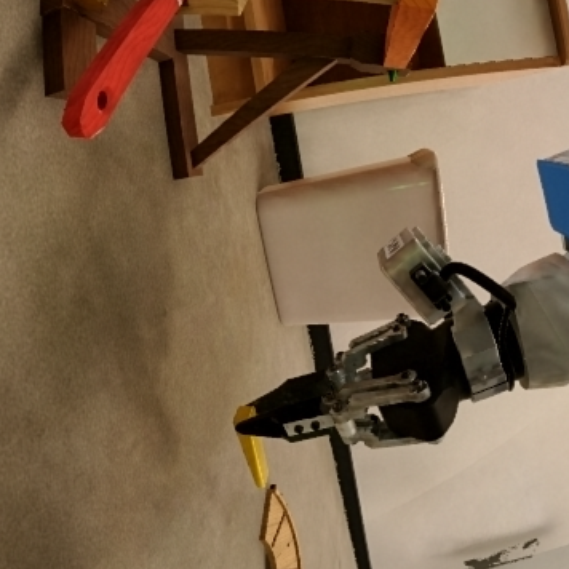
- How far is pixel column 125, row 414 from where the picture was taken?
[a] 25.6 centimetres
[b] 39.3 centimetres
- [a] 25.6 centimetres
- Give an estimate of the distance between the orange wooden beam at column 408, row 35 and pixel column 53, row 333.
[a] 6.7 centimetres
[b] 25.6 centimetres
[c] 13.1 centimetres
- [b] 25.6 centimetres
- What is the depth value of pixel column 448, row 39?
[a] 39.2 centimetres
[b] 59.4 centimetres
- [a] 39.2 centimetres
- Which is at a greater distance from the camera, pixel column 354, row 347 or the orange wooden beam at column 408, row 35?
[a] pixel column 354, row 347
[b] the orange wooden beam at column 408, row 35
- [a] pixel column 354, row 347
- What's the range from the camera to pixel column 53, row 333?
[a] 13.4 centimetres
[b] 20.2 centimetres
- [b] 20.2 centimetres
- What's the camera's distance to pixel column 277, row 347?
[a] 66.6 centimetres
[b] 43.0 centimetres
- [a] 66.6 centimetres
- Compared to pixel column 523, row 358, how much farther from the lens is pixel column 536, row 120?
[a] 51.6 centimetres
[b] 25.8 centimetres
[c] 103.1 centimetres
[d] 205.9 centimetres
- [a] 51.6 centimetres
